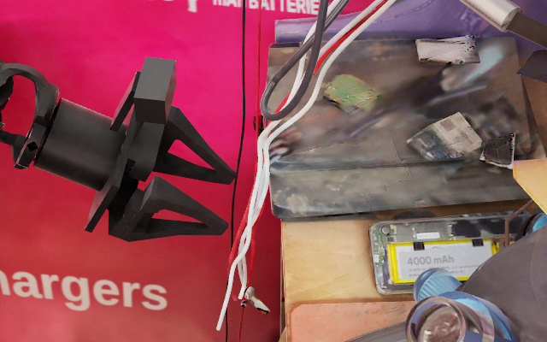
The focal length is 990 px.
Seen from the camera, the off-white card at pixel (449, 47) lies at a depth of 39.4 in.
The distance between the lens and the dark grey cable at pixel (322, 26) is 25.5 in.
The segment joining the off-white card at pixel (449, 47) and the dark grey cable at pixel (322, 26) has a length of 15.1 in.
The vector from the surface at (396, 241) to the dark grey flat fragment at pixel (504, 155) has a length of 5.1 in.
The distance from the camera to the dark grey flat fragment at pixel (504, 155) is 35.7 in.
